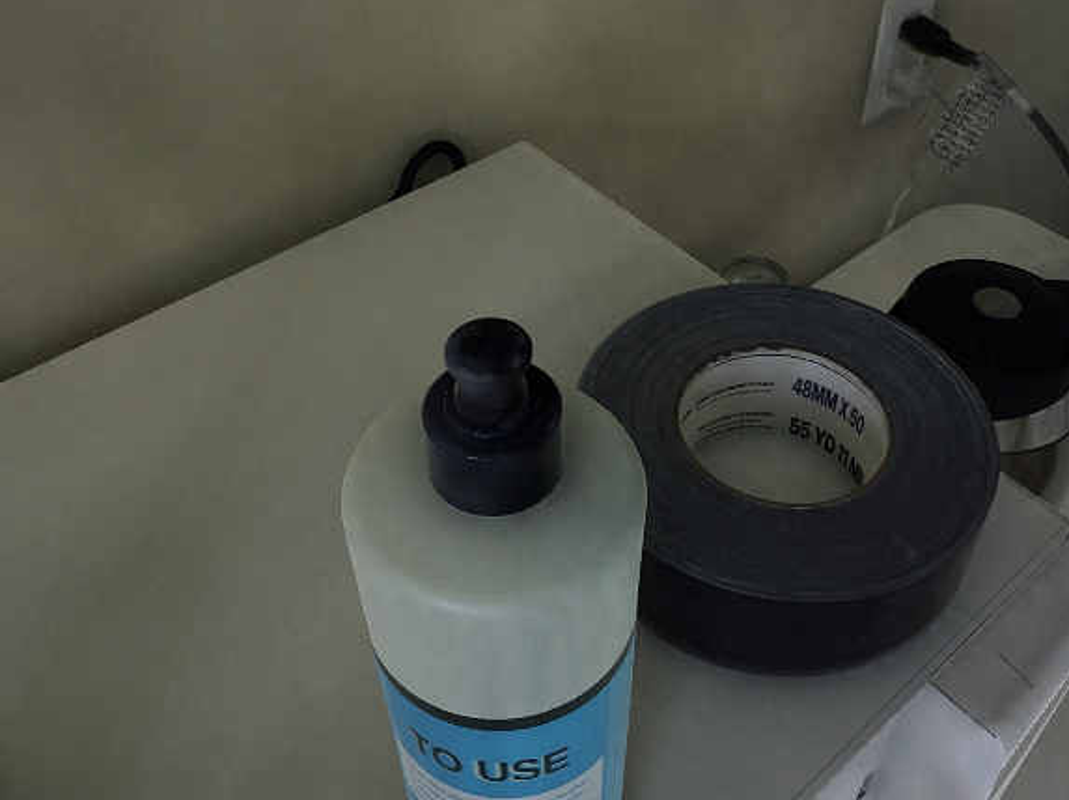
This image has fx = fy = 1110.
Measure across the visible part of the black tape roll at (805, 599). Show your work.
True size ≈ 15.8 cm
Edge pixels: (753, 281), (853, 669)
Size in pixels = sqrt((853 - 753)^2 + (669 - 281)^2) = 401 px
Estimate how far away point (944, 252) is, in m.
1.047
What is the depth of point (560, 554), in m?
0.208
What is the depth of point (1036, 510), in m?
0.438
